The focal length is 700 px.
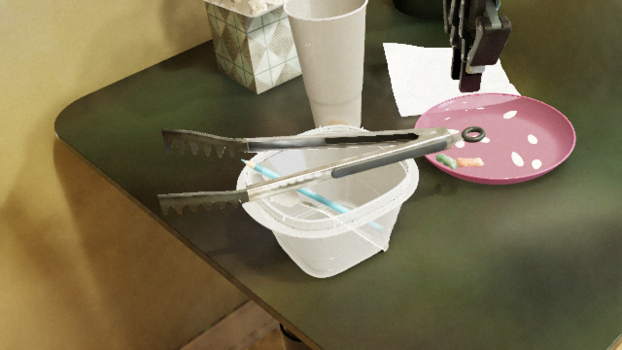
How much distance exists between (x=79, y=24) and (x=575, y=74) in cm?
70.7

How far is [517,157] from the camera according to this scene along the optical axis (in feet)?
2.693

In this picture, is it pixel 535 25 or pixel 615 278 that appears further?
pixel 535 25

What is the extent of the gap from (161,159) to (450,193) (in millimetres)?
370

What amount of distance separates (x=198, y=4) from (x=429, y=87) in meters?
0.414

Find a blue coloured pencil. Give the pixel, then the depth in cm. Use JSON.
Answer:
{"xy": [343, 209], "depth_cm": 72.9}

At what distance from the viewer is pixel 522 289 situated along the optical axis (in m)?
0.663

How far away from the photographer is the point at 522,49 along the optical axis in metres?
1.043

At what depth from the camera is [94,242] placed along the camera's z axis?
1190 mm

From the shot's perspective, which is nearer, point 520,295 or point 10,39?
point 520,295

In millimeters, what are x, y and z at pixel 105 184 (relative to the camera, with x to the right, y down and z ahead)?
(-338, 15, 1158)

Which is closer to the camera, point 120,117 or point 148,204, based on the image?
point 148,204

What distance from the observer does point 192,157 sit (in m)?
0.901

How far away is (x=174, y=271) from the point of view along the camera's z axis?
52.76 inches

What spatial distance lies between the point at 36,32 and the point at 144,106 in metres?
0.177

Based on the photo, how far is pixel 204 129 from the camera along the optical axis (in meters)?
0.954

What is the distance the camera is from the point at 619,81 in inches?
37.11

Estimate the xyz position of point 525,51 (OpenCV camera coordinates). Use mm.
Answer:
(316, -183, 1038)
